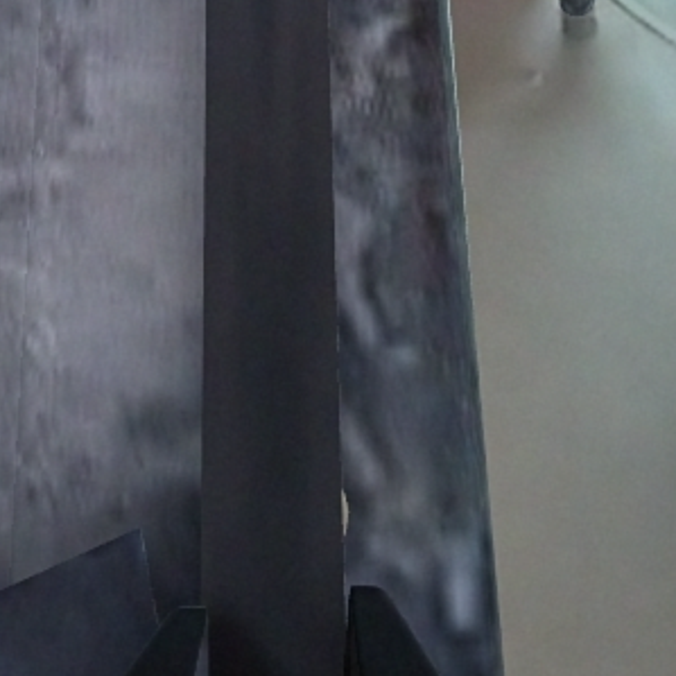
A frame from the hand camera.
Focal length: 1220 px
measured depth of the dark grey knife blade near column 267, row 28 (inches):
5
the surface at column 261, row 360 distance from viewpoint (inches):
5
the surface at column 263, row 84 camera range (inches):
5
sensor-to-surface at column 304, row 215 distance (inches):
5
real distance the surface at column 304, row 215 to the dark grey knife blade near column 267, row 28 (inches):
1
